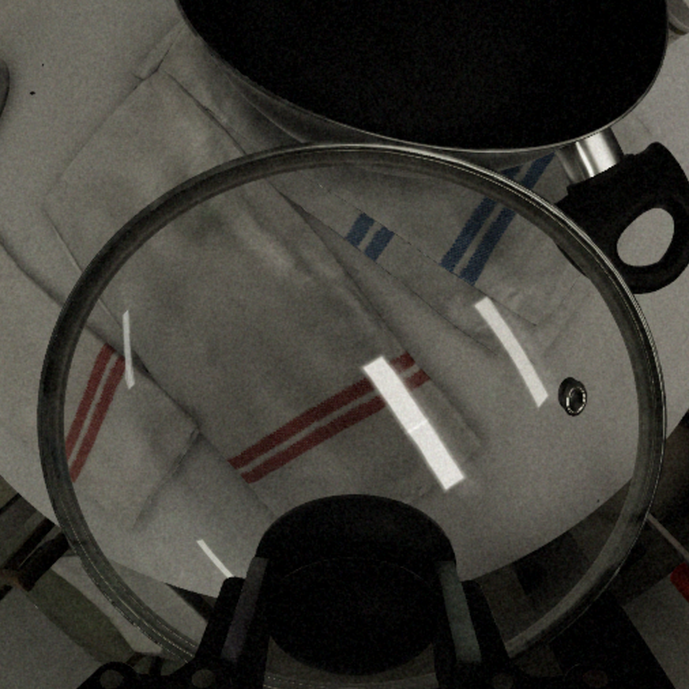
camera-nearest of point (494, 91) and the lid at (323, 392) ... The lid at (323, 392).
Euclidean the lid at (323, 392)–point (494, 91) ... 23 centimeters.
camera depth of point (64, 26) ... 20 centimeters.
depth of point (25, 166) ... 23 centimeters.
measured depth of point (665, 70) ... 20 centimeters.
